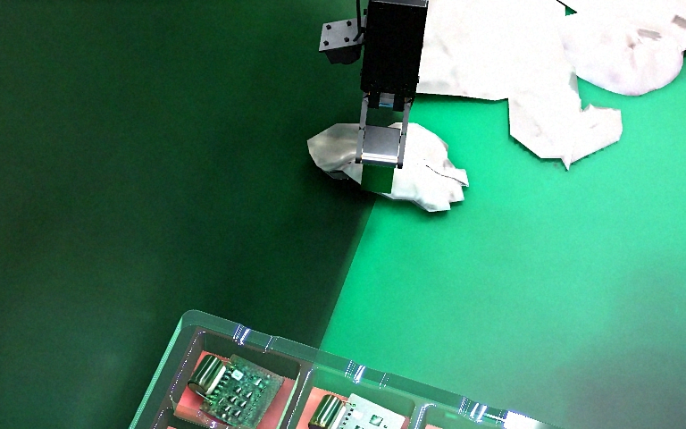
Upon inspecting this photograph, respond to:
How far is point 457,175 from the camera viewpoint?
1379 millimetres

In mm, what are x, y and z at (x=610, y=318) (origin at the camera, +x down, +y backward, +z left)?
(79, -1315, -202)

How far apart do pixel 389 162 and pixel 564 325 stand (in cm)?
18.6

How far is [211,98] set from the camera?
1.421 meters

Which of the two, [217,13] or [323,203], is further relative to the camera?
[217,13]

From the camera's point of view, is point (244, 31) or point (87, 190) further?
point (244, 31)

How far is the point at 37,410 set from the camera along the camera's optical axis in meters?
1.243

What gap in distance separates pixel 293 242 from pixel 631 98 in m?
0.318

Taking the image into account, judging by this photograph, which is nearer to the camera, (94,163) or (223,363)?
(223,363)

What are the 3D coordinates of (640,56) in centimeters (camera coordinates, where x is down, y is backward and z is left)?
(-13.1, -144.7, -24.7)

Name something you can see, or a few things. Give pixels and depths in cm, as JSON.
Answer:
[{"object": "white wipe", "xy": [614, 68], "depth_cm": 144.3}]

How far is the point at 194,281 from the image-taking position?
131.5 centimetres

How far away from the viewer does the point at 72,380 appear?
125.9 cm

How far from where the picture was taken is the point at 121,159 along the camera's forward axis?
137.9cm

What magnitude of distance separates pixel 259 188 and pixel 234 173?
0.079 feet

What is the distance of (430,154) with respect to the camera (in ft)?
4.509

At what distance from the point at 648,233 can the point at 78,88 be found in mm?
474

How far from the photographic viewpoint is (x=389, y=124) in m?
1.416
